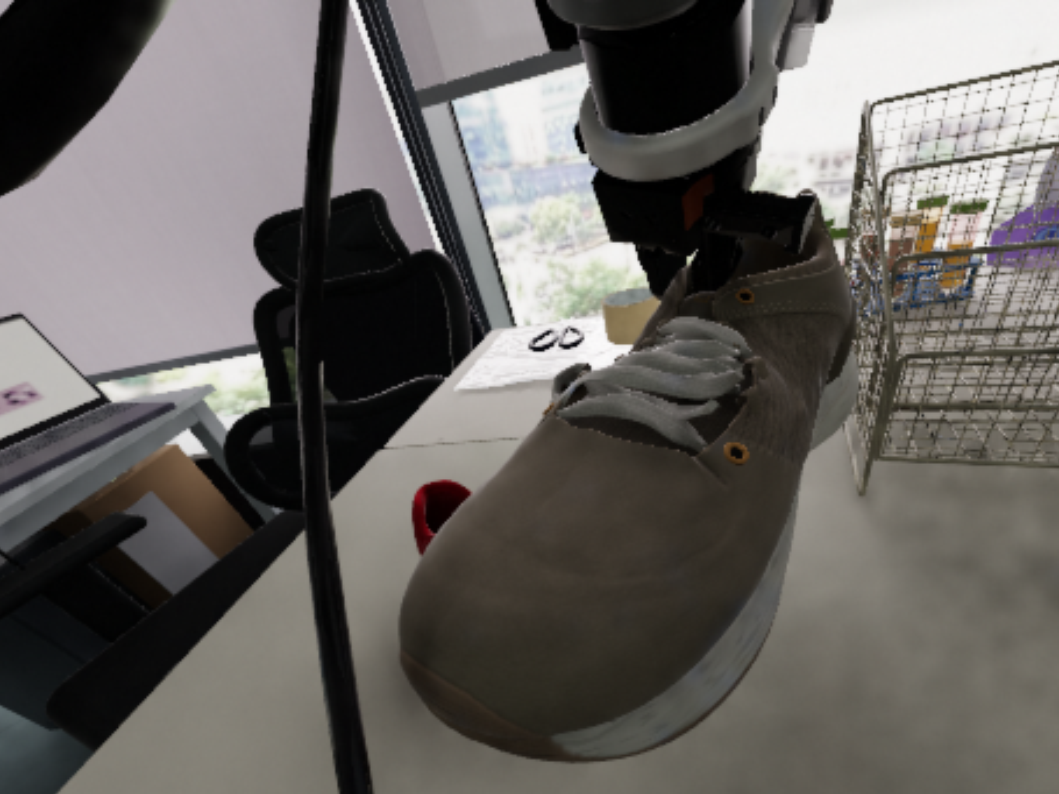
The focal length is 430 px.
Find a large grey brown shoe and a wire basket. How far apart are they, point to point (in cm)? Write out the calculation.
Large grey brown shoe: pixel (634, 520), depth ~ 9.8 cm
Wire basket: pixel (887, 406), depth ~ 26.2 cm
Gap across the image ~ 17.7 cm
Depth gap = 26.2 - 9.8 = 16.4 cm
Straight-line distance = sqrt(gap across the image**2 + depth gap**2) = sqrt(17.7**2 + 16.4**2) = 24.1 cm
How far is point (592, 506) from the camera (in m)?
0.101
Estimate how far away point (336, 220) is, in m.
0.849
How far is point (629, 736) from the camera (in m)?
0.090
